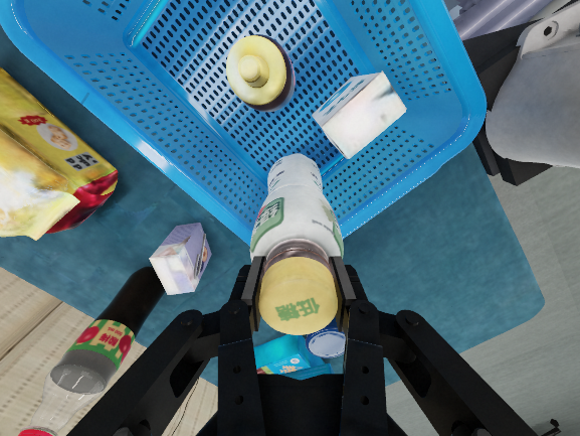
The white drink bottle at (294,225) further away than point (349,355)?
Yep
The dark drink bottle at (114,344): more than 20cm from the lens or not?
Yep
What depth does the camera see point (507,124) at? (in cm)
27.8cm
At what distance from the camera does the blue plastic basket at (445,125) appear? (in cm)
24.0cm
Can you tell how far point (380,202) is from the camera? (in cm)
25.6cm
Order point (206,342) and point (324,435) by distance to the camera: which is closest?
Point (324,435)
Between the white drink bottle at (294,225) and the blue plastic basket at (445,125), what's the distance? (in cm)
20.5cm
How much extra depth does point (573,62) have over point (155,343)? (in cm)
12.3cm
